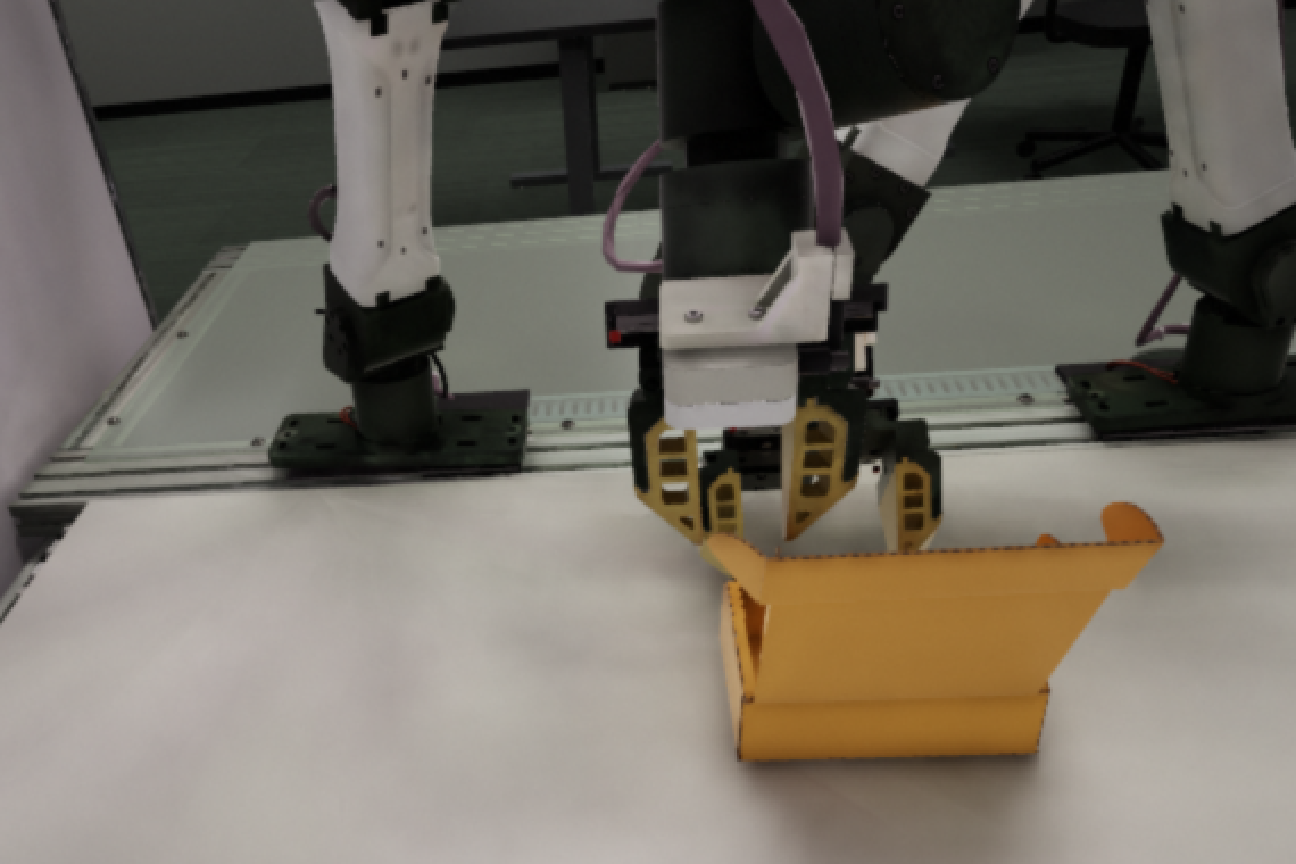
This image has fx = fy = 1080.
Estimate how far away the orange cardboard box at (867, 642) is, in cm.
51.6
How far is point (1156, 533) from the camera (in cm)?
40.4
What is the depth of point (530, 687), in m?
0.624
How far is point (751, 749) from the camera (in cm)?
55.5
